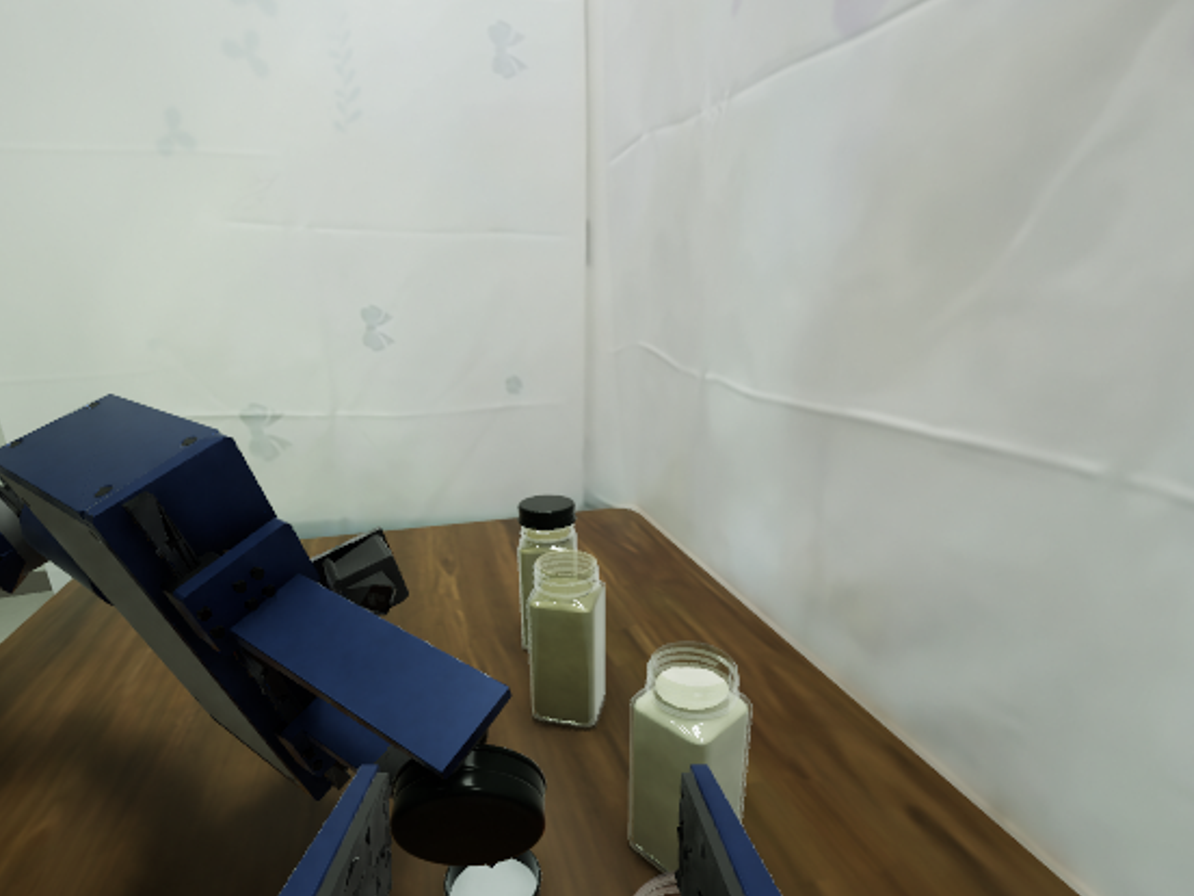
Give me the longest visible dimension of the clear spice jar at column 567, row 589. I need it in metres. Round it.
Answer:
I'd guess 0.11 metres.
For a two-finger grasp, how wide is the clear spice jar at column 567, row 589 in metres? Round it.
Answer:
0.05 metres
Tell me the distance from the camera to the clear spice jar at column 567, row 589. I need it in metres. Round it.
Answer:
The camera is 0.35 metres from the clear spice jar at column 567, row 589.
